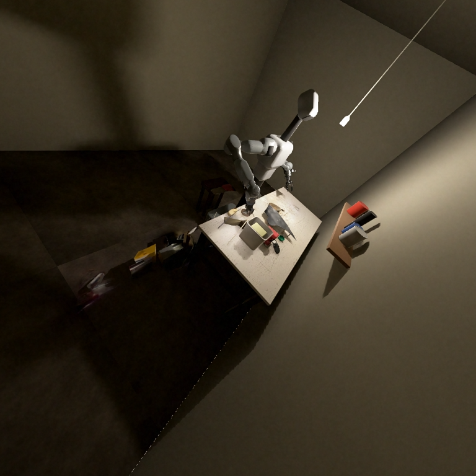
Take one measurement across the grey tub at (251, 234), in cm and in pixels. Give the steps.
True size ≈ 22.9 cm
Opposite edges: (244, 243), (264, 223)
Apparent size = sqrt((264 - 244)^2 + (243 - 223)^2) = 28 px
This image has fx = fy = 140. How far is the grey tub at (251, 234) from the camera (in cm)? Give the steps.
Distance from the camera = focal length * true size / apparent size = 140 * 22.9 / 28 = 114.5 cm
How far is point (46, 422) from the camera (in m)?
0.828
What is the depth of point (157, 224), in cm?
183.1
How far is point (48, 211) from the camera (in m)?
1.418
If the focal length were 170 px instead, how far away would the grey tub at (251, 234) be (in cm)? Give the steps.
Distance from the camera = focal length * true size / apparent size = 170 * 22.9 / 28 = 139.0 cm
